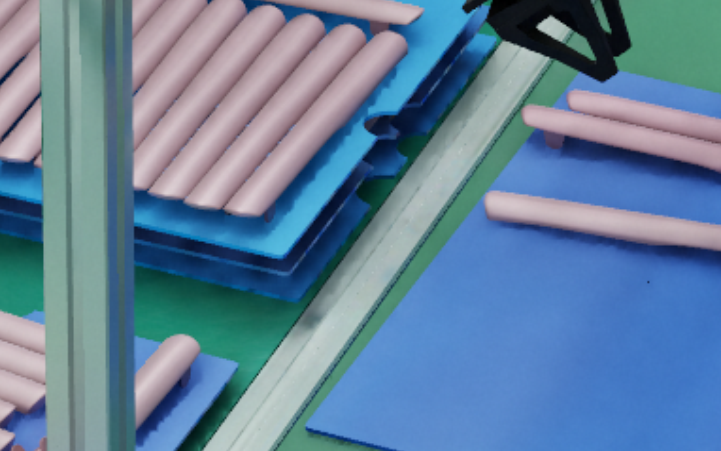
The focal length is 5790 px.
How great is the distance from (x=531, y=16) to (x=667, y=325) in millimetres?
222

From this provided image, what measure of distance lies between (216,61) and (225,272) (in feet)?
0.567

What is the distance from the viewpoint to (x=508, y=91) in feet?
13.099

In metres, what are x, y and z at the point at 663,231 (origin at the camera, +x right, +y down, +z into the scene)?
(0.200, 0.004, 3.815)

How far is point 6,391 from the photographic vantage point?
3609 mm

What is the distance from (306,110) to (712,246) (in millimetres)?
284

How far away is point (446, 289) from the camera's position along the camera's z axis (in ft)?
12.397

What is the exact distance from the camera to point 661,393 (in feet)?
12.074

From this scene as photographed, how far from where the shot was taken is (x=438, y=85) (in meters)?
3.991

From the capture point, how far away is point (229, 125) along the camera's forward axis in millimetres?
3805

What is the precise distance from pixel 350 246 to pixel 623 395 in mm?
244

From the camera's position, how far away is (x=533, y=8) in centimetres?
376.7

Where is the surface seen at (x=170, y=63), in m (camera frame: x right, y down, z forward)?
(-0.127, -0.109, 3.878)

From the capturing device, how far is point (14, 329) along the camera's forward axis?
3666mm
